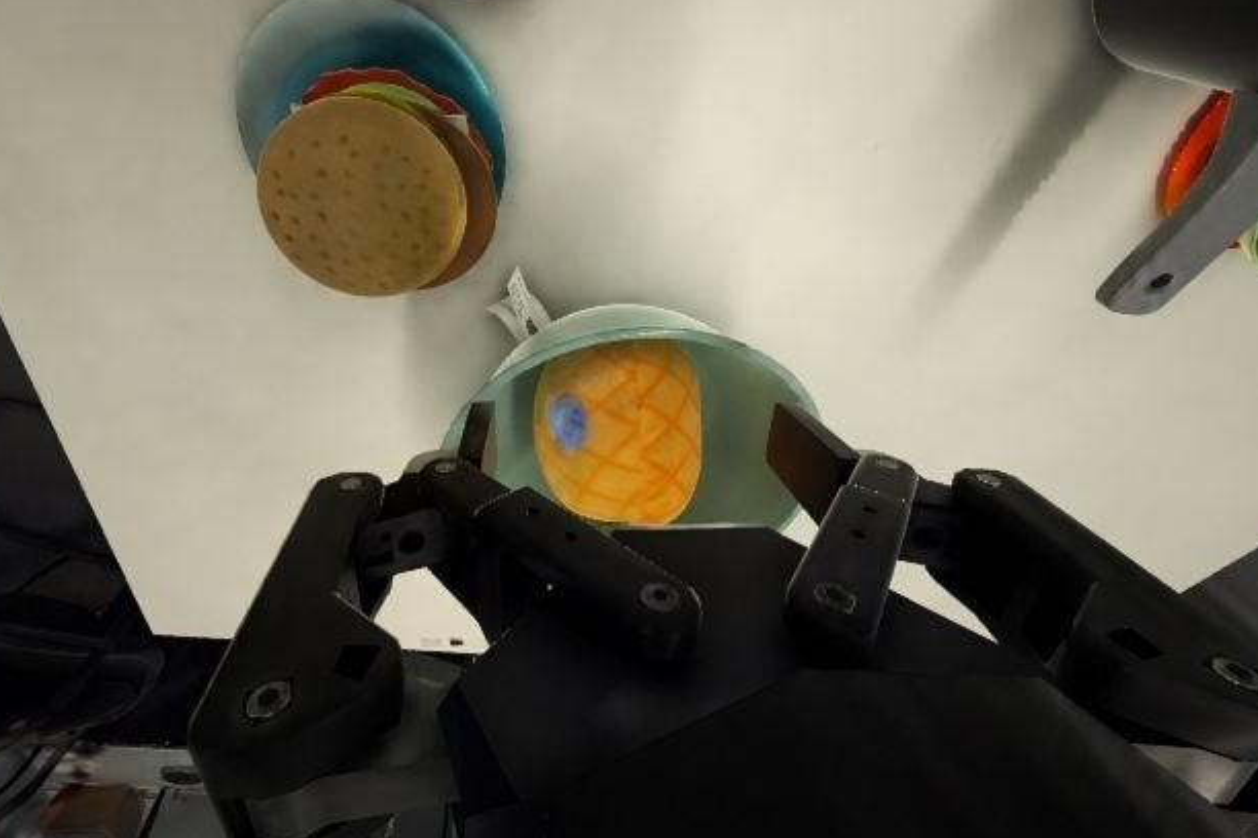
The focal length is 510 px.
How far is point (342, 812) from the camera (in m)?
0.065
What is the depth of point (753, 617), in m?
0.078
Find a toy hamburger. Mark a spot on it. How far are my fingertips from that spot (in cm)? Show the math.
Where the fingertips would meet: pixel (627, 414), depth ≈ 17.3 cm
Toy hamburger: pixel (366, 218), depth ≈ 16.3 cm
Ahead = object depth - fingertip depth = 16.3 - 17.3 = -1.0 cm
Right of the fingertips ≈ -8.3 cm
Down from the fingertips ≈ -6.2 cm
Distance = sqrt(ahead^2 + right^2 + down^2) = sqrt((-1.0)^2 + (-8.3)^2 + (-6.2)^2) = 10.4 cm
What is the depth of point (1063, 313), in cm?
28.7
